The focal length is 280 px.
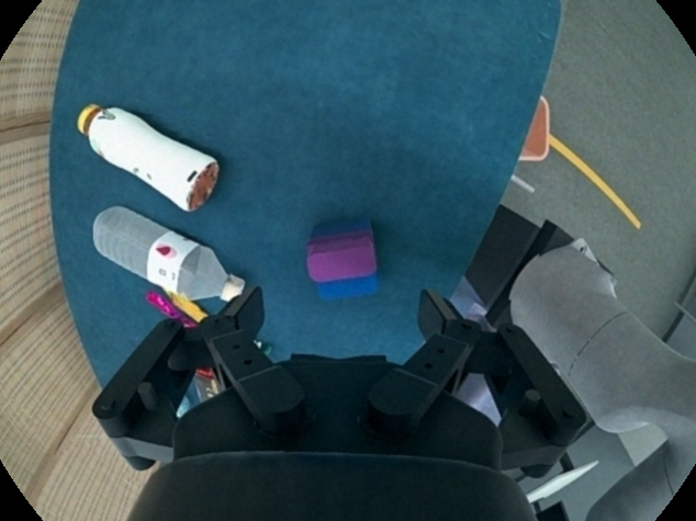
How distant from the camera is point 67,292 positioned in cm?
36.9

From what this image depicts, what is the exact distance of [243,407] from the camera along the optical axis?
0.060 metres

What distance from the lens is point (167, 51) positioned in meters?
0.214

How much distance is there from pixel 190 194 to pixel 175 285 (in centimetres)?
11.6

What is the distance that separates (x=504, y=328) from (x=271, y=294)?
0.310 meters

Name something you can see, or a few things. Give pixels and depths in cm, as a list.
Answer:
- purple block [340, 263]: 25.1 cm
- white bottle [166, 158]: 22.4 cm
- clear plastic bottle [141, 256]: 26.6 cm

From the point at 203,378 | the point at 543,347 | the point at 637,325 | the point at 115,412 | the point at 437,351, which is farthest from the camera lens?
the point at 203,378

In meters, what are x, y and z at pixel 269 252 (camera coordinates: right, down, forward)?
(-0.097, -0.009, 0.332)

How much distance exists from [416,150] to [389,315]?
217 millimetres

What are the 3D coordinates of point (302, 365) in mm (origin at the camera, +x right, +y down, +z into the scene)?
(-14, 32, 79)

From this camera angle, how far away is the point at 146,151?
218 mm

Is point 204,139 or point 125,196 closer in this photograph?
point 204,139

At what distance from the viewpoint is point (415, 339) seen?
39.4 centimetres

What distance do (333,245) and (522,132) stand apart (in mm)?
262

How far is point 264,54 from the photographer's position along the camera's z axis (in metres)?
0.229

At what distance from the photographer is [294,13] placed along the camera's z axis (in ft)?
0.682

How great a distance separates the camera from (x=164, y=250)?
0.891 ft

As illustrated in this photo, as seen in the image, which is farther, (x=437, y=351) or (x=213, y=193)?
(x=213, y=193)
